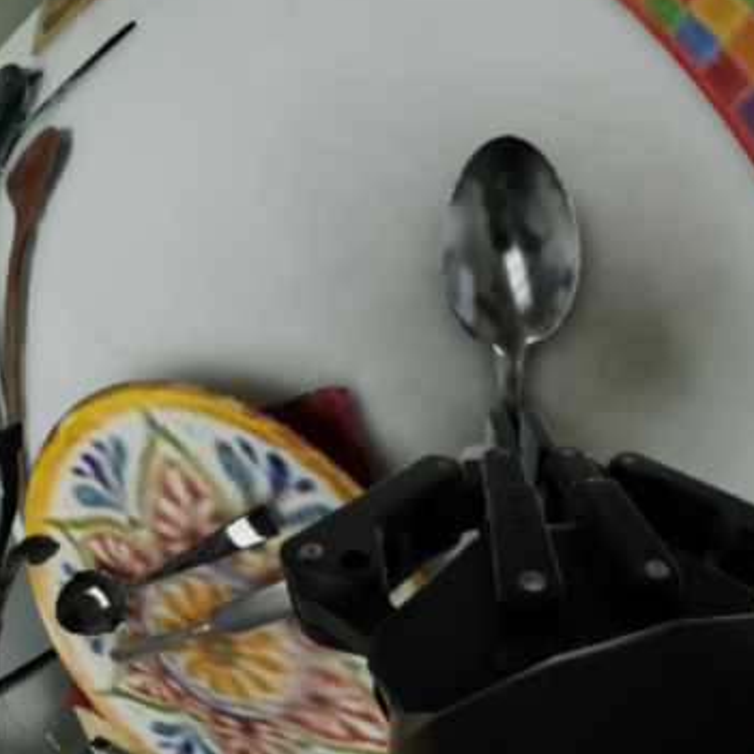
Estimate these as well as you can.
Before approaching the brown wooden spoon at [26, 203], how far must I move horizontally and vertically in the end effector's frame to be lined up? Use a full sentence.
The in-plane displacement from the gripper axis to the brown wooden spoon at [26, 203] amounts to 341 mm left and 146 mm up.
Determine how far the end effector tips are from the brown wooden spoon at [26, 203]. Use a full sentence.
Right now, the brown wooden spoon at [26, 203] is 381 mm from the gripper tips.
